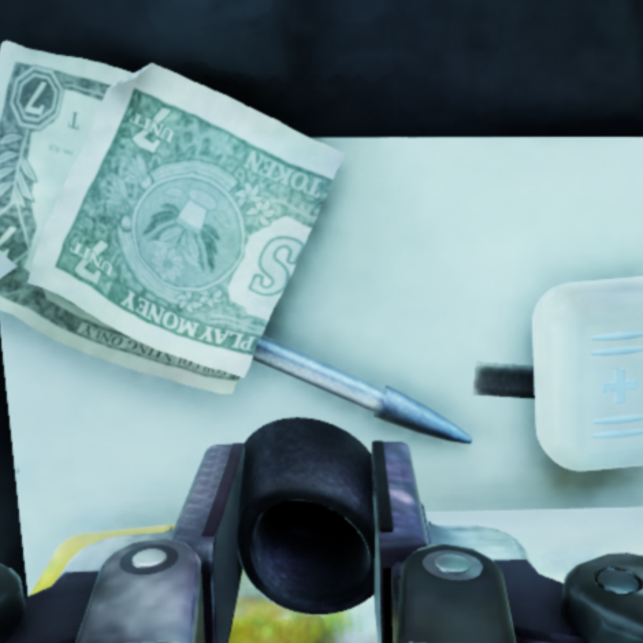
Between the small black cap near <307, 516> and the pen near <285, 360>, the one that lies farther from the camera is the pen.
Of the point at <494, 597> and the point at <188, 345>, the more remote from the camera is the point at <188, 345>.
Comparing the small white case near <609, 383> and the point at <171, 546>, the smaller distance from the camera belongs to the point at <171, 546>.
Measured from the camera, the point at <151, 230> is 21cm away.
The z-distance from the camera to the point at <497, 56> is 22cm.
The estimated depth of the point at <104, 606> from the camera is 9cm.
